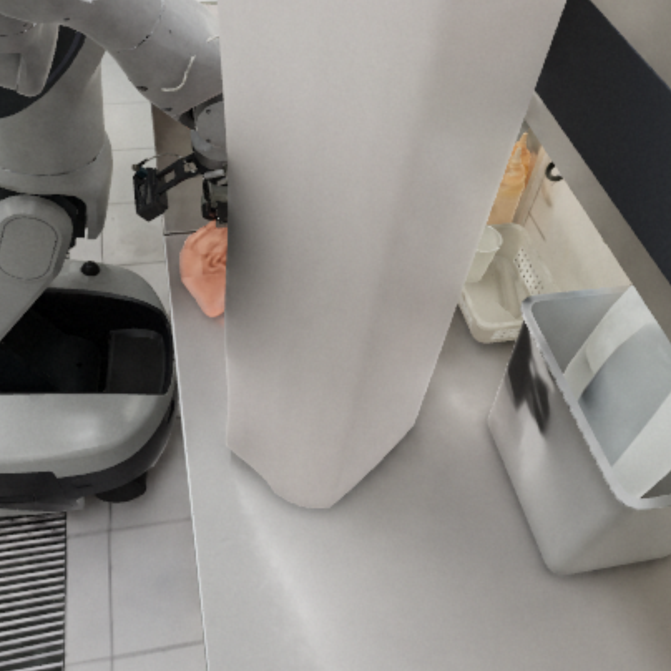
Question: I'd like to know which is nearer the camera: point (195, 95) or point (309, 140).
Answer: point (309, 140)

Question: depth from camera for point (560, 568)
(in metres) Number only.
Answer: 0.838

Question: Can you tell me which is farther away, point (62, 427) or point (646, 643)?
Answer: point (62, 427)

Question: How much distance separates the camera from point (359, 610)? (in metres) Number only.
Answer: 0.802

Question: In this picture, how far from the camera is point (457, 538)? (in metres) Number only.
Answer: 0.870

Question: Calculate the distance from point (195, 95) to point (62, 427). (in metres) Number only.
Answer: 0.967

